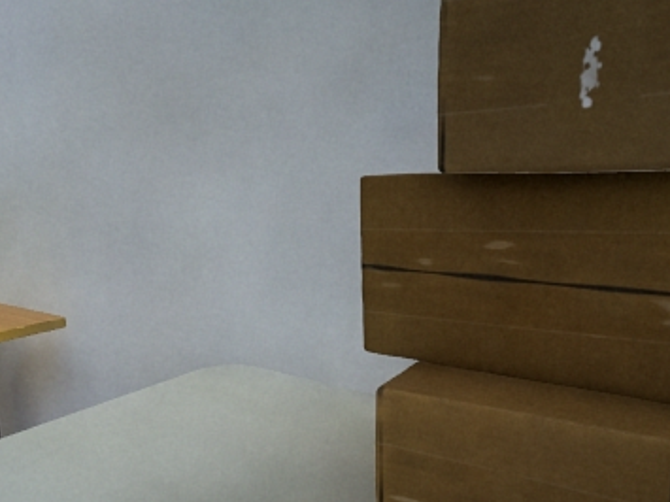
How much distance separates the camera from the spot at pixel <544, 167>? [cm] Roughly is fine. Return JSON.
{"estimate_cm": 24}
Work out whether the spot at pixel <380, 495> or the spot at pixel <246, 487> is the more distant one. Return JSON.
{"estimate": "spot at pixel <246, 487>"}
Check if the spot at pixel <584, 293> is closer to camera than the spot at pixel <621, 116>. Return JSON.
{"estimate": false}
